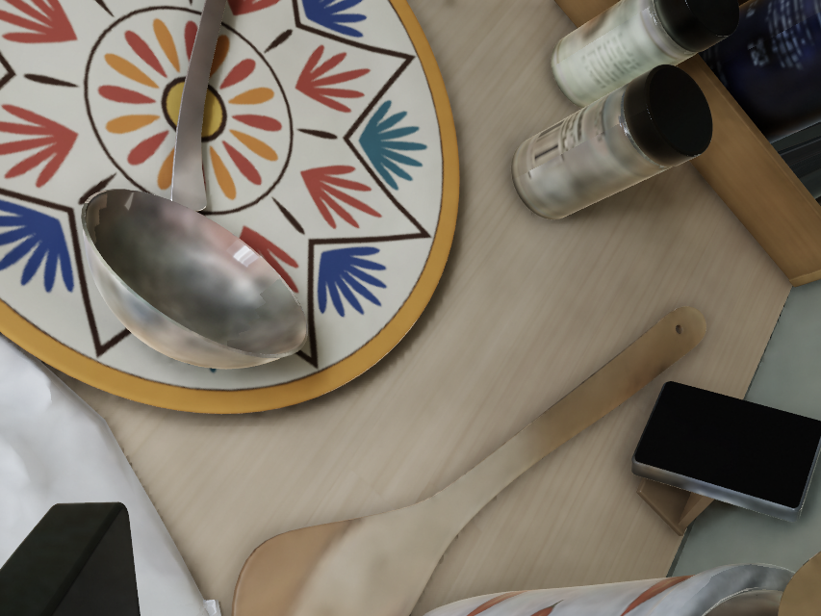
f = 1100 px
TCP vertical move in camera frame for the wooden spatula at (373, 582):
down
fingers to the steel ladle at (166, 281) forward along the gripper's pointing direction:
12.5 in
the wooden spatula offset from the jaw tips along pointing direction:
12.0 in
fingertip plane to the spice jar at (576, 161):
17.4 in
the spot at pixel (229, 100) ahead of fingertips along the gripper's pointing direction:
15.1 in
the spot at pixel (615, 612) camera range:
14.9 in
the wooden spatula left-right relation to gripper:
left
